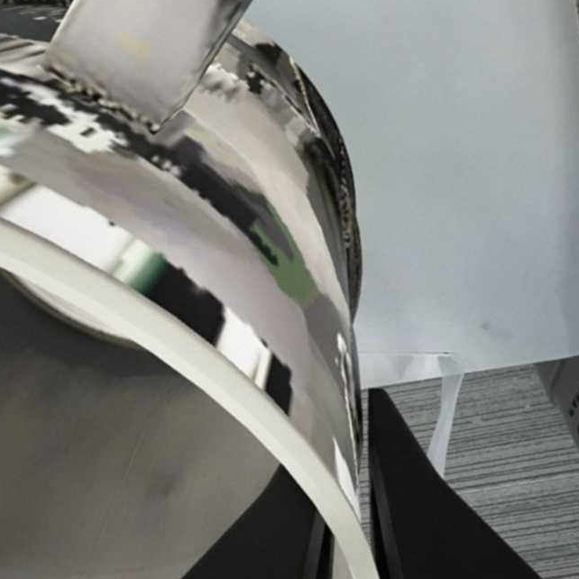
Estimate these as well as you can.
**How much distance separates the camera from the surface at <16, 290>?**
25.1 centimetres

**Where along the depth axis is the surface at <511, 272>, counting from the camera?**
41.6 centimetres

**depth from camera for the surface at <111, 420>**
22.6 centimetres

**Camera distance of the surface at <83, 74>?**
7.6 centimetres

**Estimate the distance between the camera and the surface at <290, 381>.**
7.3 centimetres

